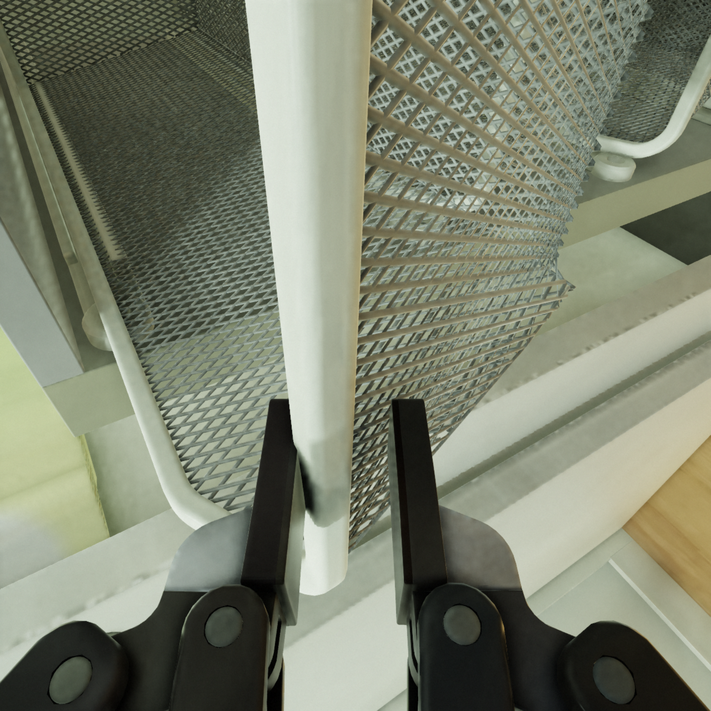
When you look at this photo, can you tell me which of the two, the basket at (x=321, y=187) or point (x=385, y=643), is positioned farther away from the camera that took it?
Point (x=385, y=643)

Which one's further back, point (x=8, y=665) or point (x=342, y=318)?
Point (x=8, y=665)

Check which of point (x=99, y=564) and point (x=205, y=705) is farther from the camera.
Point (x=99, y=564)

i need the depth for point (x=214, y=569)
Use cm.
Roughly 7.9 cm

How far away from the viewer does point (x=329, y=324) sit (cm)?
Roughly 6.2 cm

